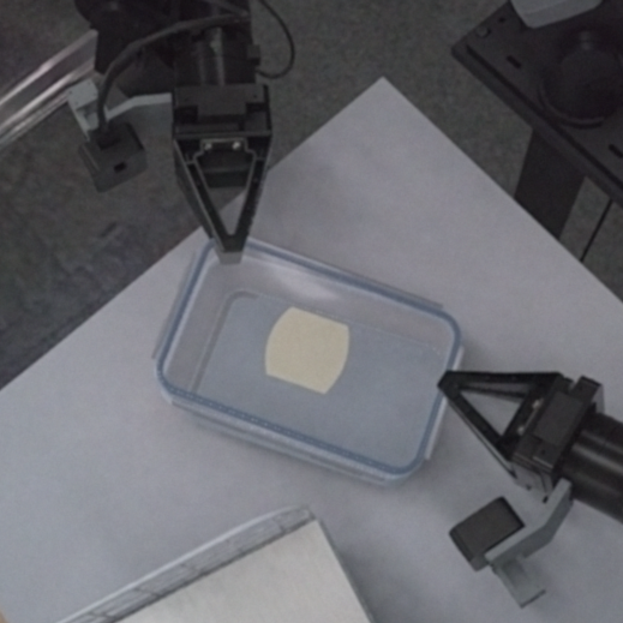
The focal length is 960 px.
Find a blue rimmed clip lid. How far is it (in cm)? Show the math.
Pixel: (333, 367)
Edge pixels: (171, 307), (447, 407)
Span in pixels = sqrt((447 - 171)**2 + (407 - 307)**2) = 294 px
Real span ~ 19.9 cm
Depth = focal length * real span / span in pixels = 960 * 19.9 / 294 = 65.0 cm
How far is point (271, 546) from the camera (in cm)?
50.2
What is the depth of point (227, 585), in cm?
49.8
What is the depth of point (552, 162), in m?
0.826
